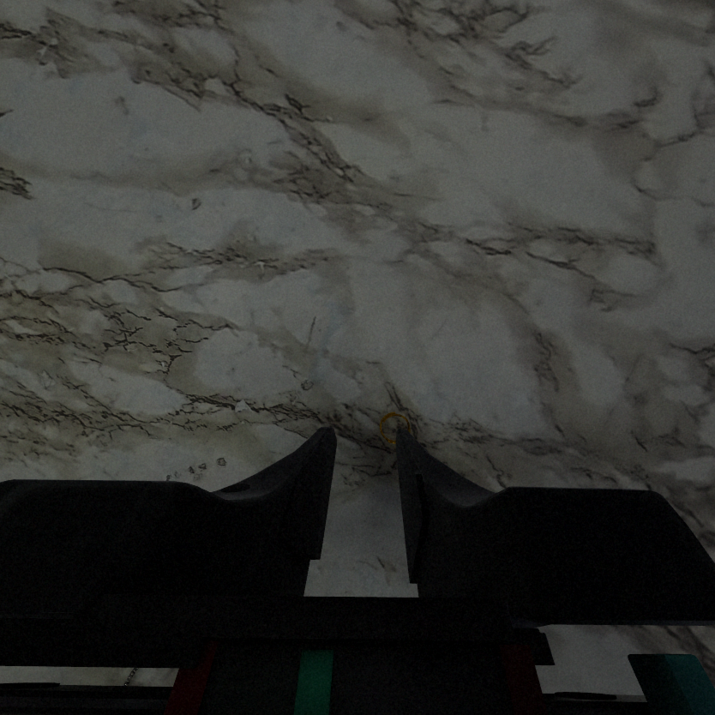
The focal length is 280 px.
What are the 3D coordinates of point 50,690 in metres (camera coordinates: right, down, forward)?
(-0.029, 0.033, 0.027)

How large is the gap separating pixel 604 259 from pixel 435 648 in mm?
241

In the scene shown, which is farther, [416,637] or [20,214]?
[20,214]

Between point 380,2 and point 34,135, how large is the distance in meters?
0.241

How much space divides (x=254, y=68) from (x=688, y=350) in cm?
34.1

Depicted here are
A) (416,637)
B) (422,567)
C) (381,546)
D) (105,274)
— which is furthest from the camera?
(105,274)

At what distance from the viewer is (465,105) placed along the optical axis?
195mm

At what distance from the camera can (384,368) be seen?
181 millimetres

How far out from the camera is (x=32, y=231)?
0.200 m

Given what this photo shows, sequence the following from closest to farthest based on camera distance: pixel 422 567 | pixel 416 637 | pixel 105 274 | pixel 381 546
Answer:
pixel 416 637 < pixel 422 567 < pixel 381 546 < pixel 105 274

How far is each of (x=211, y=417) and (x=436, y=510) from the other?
16.1 centimetres

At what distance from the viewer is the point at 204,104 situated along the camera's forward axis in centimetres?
20.3

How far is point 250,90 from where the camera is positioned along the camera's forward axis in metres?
0.202

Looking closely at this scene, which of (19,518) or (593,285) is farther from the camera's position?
(593,285)

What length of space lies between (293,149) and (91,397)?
20.5cm

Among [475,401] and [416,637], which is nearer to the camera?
[416,637]

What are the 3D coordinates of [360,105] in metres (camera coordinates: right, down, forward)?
(0.005, -0.163, 0.198)

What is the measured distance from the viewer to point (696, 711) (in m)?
0.019

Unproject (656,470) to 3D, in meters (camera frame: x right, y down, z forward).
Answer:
(0.198, 0.076, 0.166)

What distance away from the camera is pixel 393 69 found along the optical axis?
7.85 inches

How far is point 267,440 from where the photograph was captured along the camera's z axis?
0.591 feet

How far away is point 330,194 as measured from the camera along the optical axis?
0.634ft

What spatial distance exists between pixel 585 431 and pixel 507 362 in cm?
6.8
